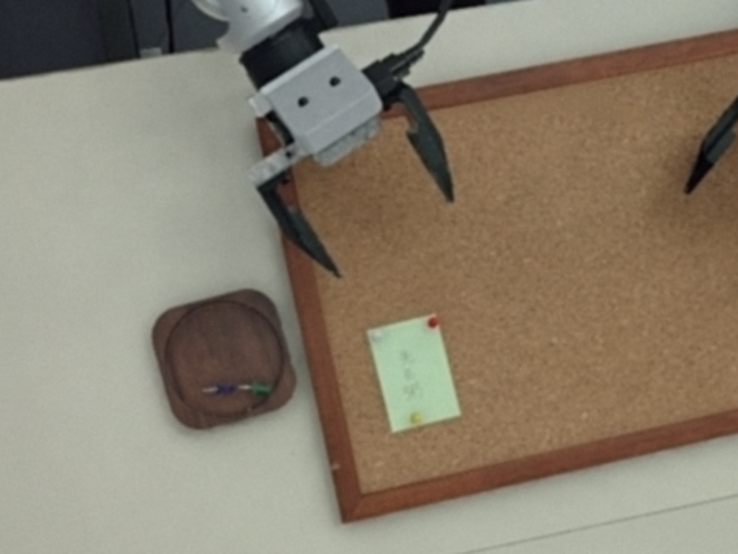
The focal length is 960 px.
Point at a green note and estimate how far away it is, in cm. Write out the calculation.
Pixel: (405, 346)
Edge pixels: (401, 322), (426, 423)
Apparent size = sqrt((426 - 401)^2 + (423 - 322)^2) = 104 px
Real size: about 7.5 cm
Distance = focal length * real size / apparent size = 960 * 7.5 / 104 = 69.2 cm
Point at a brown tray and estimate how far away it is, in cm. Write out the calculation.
Pixel: (222, 353)
Edge pixels: (161, 375), (286, 341)
Apparent size = sqrt((286 - 161)^2 + (375 - 341)^2) = 130 px
Real size: about 9.1 cm
Distance = focal length * real size / apparent size = 960 * 9.1 / 130 = 67.2 cm
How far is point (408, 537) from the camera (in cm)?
71.6
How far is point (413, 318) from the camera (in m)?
0.70
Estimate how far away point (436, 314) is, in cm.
70.2
